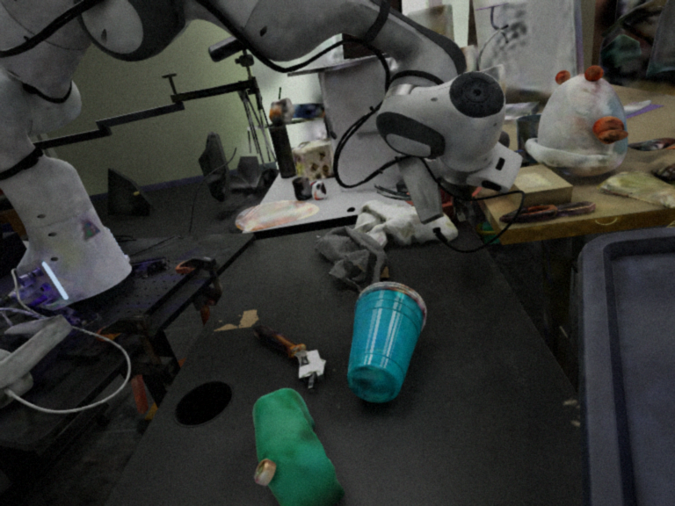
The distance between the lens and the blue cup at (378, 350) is 463 millimetres.
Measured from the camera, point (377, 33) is 598 millimetres away.
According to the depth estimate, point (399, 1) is 1238 millimetres from the camera.
